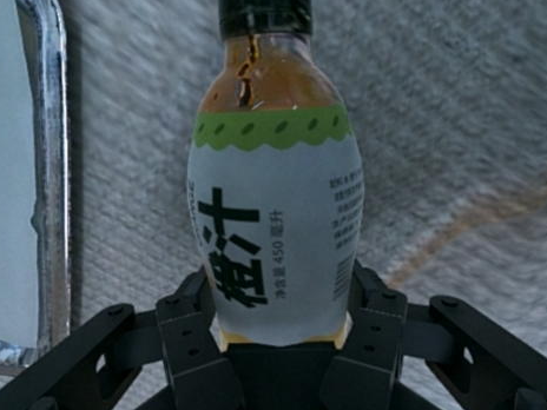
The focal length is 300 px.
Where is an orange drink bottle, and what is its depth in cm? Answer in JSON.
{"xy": [284, 140], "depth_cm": 8.5}
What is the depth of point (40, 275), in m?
0.195
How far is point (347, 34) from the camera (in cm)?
14.8
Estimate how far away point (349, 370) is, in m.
0.062
